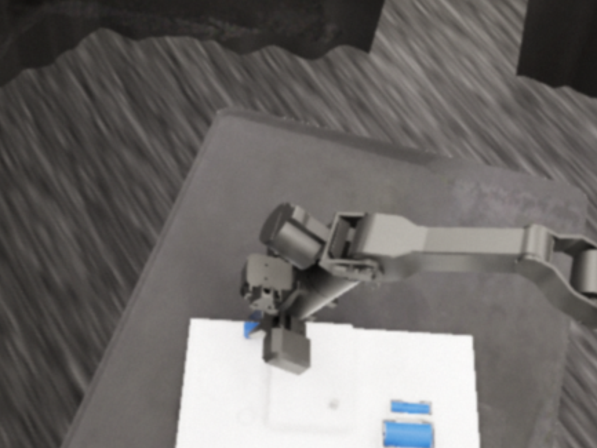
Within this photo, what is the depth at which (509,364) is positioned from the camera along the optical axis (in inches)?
55.56

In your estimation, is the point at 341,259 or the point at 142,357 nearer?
the point at 341,259

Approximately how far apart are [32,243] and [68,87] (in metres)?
0.479

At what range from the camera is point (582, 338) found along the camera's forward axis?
2315 millimetres

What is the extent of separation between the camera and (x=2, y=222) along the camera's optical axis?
2.400m

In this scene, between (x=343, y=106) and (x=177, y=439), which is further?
(x=343, y=106)

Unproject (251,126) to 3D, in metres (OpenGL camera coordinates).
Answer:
(-0.073, 0.152, -1.633)

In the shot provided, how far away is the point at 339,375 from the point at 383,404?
0.225ft

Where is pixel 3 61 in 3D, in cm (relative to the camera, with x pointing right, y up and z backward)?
(-71.8, 39.6, -258.3)

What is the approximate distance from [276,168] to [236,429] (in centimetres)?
43.3

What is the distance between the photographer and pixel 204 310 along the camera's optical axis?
4.696ft

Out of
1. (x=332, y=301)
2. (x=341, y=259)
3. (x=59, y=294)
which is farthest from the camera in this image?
(x=59, y=294)

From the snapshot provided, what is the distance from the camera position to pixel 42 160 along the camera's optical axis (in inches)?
98.91

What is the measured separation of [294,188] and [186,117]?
1110 mm

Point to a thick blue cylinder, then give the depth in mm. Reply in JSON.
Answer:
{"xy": [411, 439], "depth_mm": 1300}

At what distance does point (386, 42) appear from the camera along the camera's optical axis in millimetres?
2829

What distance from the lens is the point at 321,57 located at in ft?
9.115

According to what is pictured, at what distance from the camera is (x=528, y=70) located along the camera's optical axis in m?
2.762
